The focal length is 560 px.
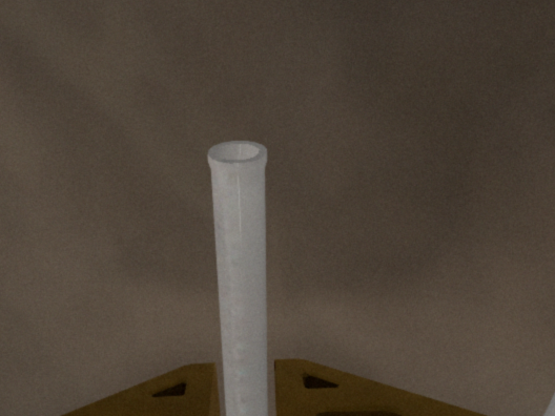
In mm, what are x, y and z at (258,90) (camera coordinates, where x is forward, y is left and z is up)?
(92, 3, 19)

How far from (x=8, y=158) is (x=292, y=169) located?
0.050 metres

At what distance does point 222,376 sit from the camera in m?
0.120

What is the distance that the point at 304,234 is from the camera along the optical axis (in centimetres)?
10.4

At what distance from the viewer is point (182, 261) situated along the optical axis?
0.107 m

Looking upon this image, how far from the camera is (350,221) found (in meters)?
0.103

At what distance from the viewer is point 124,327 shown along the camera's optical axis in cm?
11.4

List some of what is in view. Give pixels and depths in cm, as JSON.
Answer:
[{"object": "tube", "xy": [243, 244], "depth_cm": 7.1}]

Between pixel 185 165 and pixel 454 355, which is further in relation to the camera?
pixel 454 355

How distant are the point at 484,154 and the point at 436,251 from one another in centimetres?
2.0

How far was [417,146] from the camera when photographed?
97 millimetres

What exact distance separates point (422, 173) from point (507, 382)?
0.175 feet

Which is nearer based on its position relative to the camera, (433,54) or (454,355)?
(433,54)

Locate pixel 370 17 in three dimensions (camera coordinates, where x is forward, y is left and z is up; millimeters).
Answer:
(87, -14, 29)

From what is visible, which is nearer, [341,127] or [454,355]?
[341,127]

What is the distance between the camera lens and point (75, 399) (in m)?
0.123

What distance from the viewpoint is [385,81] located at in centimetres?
9.2

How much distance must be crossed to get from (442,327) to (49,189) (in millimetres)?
80
